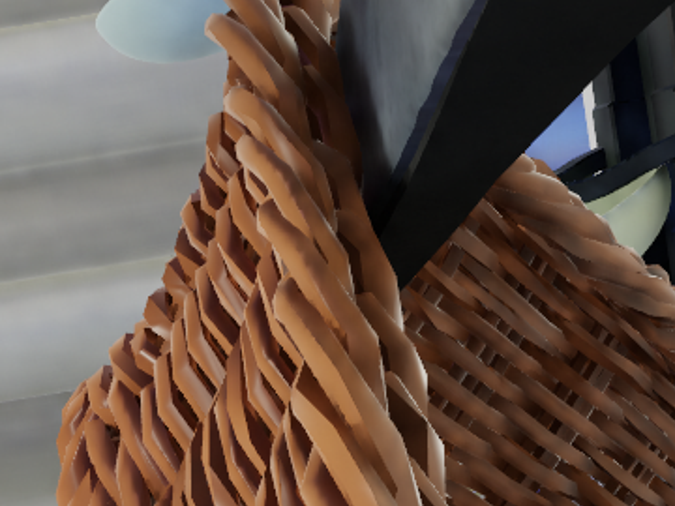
Query: Could you estimate how far the point at (550, 480) is from the camera?
Result: Around 10.2 in
Query: Could you work out the distance between the point at (550, 480) and the point at (437, 392)?
Result: Around 1.2 in
Query: What's the camera's distance to the point at (464, 278)?
Result: Around 9.4 in
Query: Give the depth of the point at (119, 486) relative to the camera.
Result: Around 7.5 in
Query: Is the camera more than 10 in away from the point at (102, 445)? Answer yes or no.
Result: No
